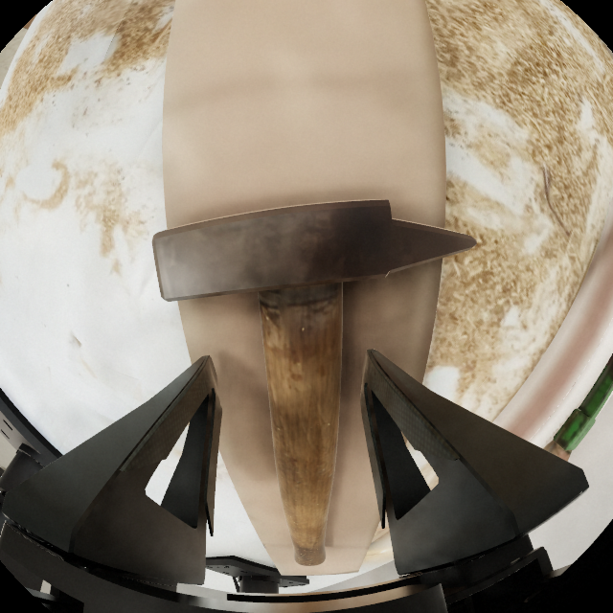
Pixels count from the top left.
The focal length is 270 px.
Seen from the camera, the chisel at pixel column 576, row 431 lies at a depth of 0.113 meters.
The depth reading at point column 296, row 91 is 0.071 meters.
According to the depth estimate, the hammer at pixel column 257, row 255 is 0.074 meters from the camera.
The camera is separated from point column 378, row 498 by 0.073 meters.
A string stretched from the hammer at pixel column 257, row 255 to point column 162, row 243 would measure 0.029 meters.
